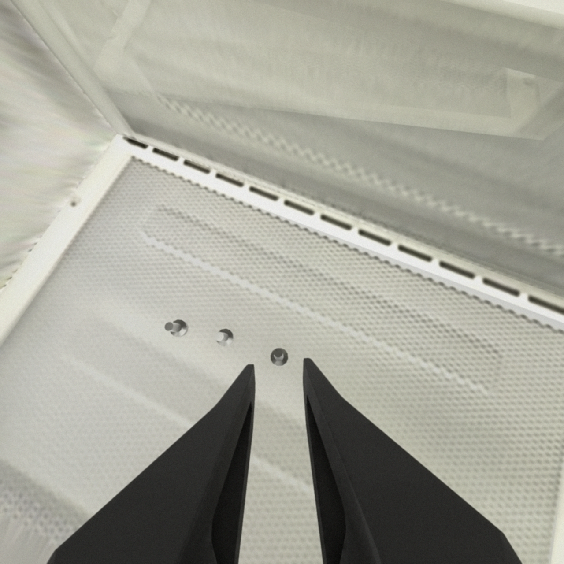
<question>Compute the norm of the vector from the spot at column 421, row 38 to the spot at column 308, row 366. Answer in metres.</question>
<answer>0.103 m</answer>
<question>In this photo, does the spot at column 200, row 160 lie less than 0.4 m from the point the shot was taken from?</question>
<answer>Yes</answer>
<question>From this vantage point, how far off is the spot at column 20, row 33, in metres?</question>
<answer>0.110 m</answer>
